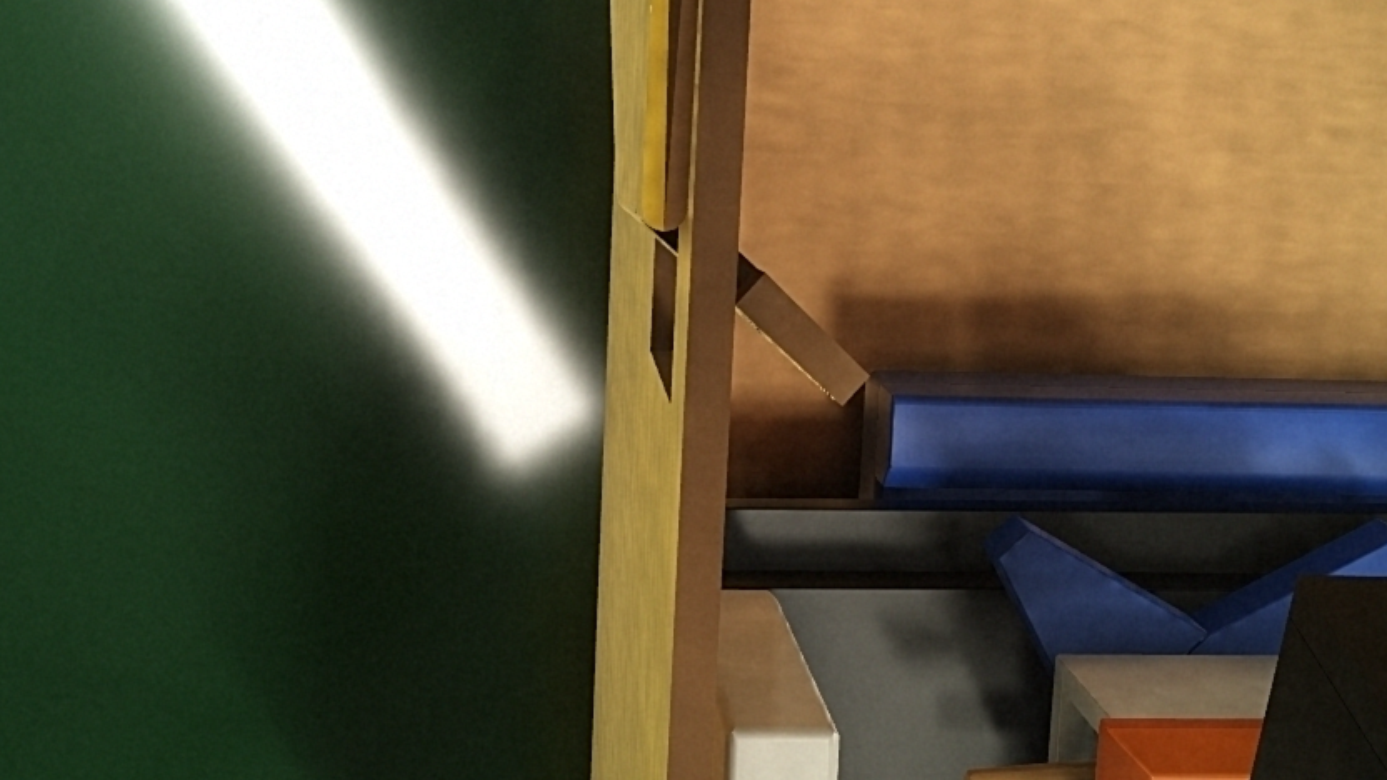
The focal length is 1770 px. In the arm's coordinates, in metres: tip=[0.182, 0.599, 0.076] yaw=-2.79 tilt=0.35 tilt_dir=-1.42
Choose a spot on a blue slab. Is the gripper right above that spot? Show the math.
Blue slab: pixel (1386, 435)
Where the gripper would land: (550, 306)
Gap right in the image ≈ 0.083 m
Gap up in the image ≈ -0.011 m
Image right, in the arm's axes = (cos(yaw), sin(yaw)) = (cos(-2.79), sin(-2.79)) = (-0.939, -0.344)
Image up, in the arm's axes = (-sin(yaw), cos(yaw)) = (0.344, -0.939)
Move = gap right × image right + gap up × image up = 0.083 × (-0.939, -0.344) + (-0.011) × (0.344, -0.939) = (-0.082, -0.018) m
New position = tip + move = (0.182, 0.599) + (-0.082, -0.018) = (0.100, 0.581) m
Length of the move = √((-0.082)² + (-0.018)²) = 0.084 m
Lined up (within 0.02 m)? 0.084 ≥ 0.02, so no
